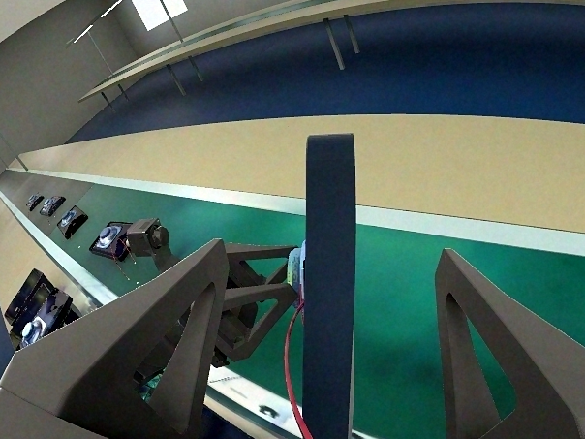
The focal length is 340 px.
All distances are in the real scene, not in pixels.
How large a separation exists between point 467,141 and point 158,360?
0.817 metres

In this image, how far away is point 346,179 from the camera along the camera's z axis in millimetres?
120

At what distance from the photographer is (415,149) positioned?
2.718ft

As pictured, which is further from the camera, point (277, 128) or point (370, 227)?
point (277, 128)

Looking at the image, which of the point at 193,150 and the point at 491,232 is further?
the point at 193,150

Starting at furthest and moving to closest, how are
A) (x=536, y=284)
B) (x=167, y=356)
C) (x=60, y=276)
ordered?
(x=60, y=276)
(x=536, y=284)
(x=167, y=356)

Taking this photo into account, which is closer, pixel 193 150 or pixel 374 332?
pixel 374 332

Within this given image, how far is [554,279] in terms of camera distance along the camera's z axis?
0.456 meters

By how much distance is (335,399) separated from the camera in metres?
0.116

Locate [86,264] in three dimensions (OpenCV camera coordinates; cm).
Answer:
(-74.9, 16.3, 108.8)

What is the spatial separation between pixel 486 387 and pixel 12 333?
1321 mm

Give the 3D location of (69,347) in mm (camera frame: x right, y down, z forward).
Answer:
(-42, 24, 52)

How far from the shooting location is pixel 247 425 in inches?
19.98

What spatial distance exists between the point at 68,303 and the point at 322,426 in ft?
3.064

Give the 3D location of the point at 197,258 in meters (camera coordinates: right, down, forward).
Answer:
(-0.027, 0.011, 0.095)

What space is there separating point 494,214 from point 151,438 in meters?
0.691

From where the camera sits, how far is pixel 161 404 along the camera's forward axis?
88 millimetres

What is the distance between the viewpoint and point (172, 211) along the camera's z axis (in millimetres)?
1075

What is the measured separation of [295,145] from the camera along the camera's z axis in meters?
1.058

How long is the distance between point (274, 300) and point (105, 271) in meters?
0.663

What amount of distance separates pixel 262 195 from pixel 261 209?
0.055 meters

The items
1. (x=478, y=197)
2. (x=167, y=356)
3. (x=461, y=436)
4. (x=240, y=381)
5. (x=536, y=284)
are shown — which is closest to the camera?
(x=461, y=436)

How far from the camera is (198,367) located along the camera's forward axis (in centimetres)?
9.4
